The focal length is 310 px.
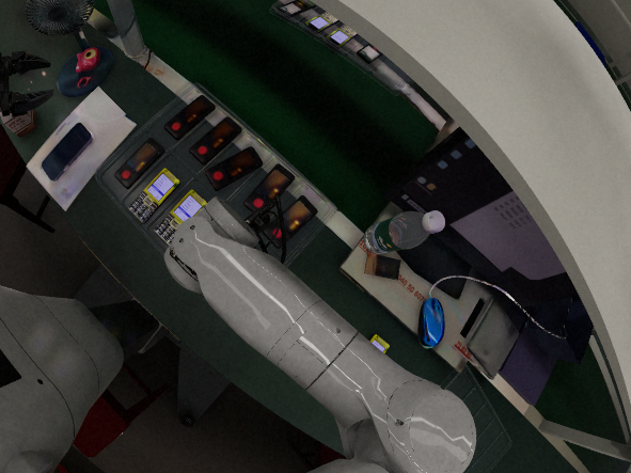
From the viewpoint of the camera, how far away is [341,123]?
769 mm

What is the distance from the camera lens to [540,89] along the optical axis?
0.247 meters

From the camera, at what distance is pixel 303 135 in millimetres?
737

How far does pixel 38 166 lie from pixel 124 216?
1.025 feet

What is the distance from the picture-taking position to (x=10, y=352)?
14.8cm

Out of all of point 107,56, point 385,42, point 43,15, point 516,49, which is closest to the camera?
point 385,42

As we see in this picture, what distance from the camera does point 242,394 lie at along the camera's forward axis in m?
1.283

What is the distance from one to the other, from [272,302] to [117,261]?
0.501 meters

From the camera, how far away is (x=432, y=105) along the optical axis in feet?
2.809

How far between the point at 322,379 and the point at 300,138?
1.991 ft

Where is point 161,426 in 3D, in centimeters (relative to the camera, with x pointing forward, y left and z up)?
(115.3, 74.0, -92.2)

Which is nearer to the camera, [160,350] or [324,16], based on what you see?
[324,16]

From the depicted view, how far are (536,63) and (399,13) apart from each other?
200 millimetres

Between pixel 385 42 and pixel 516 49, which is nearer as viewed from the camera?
pixel 385 42

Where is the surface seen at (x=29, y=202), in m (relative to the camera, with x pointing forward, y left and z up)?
(1.115, 1.517, 0.191)

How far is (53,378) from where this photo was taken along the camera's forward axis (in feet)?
0.585

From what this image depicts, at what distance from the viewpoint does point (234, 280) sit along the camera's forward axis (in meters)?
0.281
